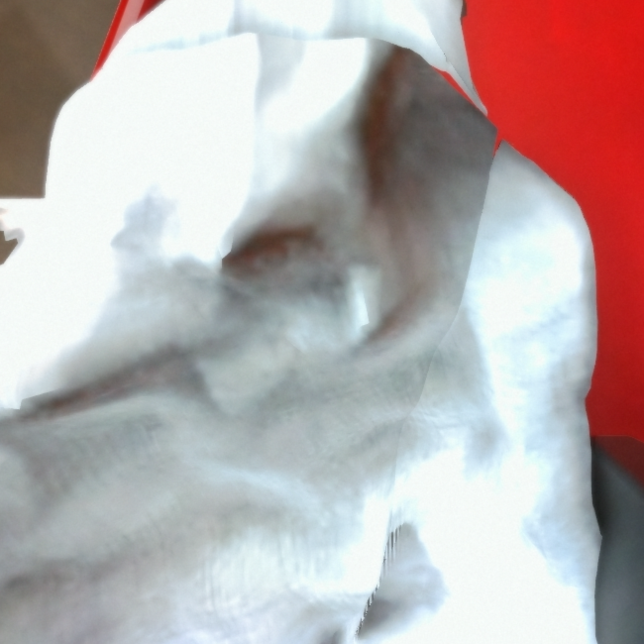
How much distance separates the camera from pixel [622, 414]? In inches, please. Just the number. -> 4.7
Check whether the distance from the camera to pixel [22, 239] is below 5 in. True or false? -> true
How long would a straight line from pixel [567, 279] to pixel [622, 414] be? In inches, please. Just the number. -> 2.8
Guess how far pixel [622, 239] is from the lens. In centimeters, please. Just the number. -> 11.9
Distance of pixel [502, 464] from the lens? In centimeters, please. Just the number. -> 6.9
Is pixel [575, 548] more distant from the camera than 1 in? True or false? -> true
